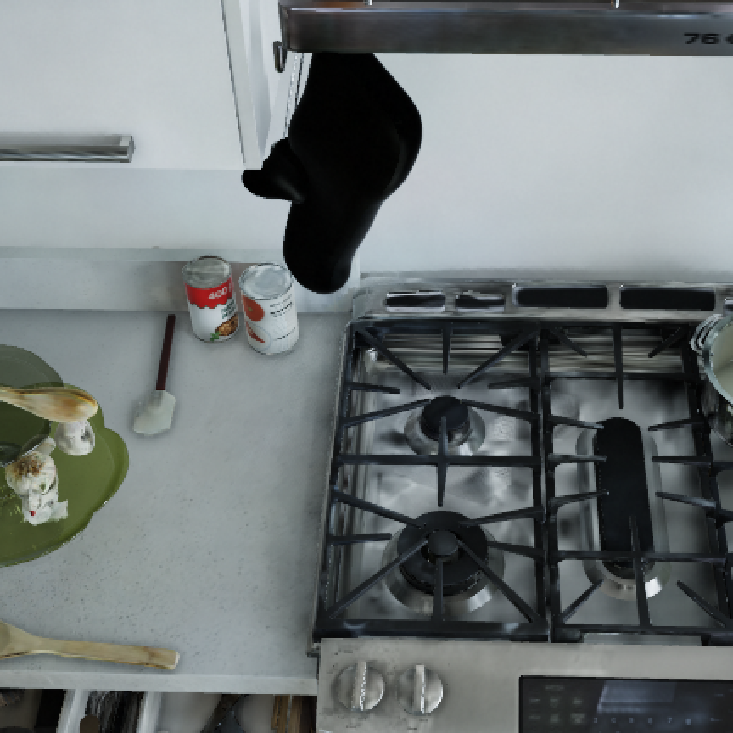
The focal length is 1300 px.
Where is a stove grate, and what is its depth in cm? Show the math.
Pixel: (375, 331)
Opposite edges: (329, 481), (540, 481)
Apparent size = 540 - 329 = 211 px
True size ≈ 27.6 cm
Depth = focal length × true size / apparent size = 1300 × 27.6 / 211 = 170.0 cm
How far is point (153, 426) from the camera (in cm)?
179.8
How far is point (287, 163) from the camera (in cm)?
142.6
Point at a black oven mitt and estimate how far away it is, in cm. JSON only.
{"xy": [335, 146], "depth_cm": 132.7}
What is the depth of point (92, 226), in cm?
188.9
